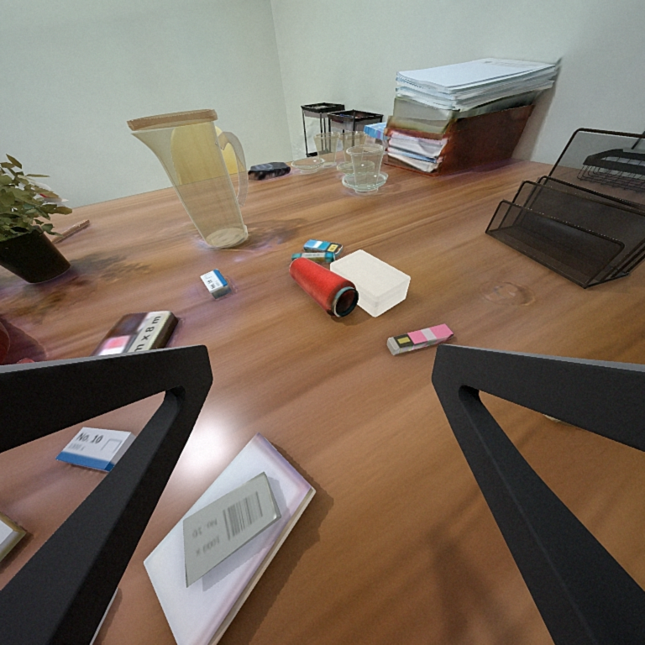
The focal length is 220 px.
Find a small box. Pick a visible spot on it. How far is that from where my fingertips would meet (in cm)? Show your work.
Where the fingertips would meet: pixel (322, 364), depth ≈ 7.5 cm
Small box: pixel (231, 532), depth ≈ 13.6 cm
Forward = object depth - fingertip depth = 13.6 - 7.5 = 6.1 cm
Right of the fingertips ≈ -5.6 cm
Down from the fingertips ≈ 11.4 cm
Straight-line distance = sqrt(forward^2 + right^2 + down^2) = sqrt(6.1^2 + (-5.6)^2 + 11.4^2) = 14.1 cm
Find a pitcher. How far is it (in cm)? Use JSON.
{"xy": [187, 152], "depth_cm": 33.3}
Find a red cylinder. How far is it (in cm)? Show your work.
Location: (341, 303)
Opposite edges: (311, 297), (335, 273)
Size in pixels = sqrt((335 - 311)^2 + (297 - 273)^2) = 34 px
Physical size ≈ 4.6 cm
Distance from the camera = focal length * physical size / size in pixels = 220 * 4.6 / 34 = 29.8 cm
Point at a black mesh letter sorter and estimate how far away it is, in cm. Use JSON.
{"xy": [577, 242], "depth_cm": 29.3}
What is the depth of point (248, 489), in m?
0.15
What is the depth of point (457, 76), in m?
0.59
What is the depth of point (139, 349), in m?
0.26
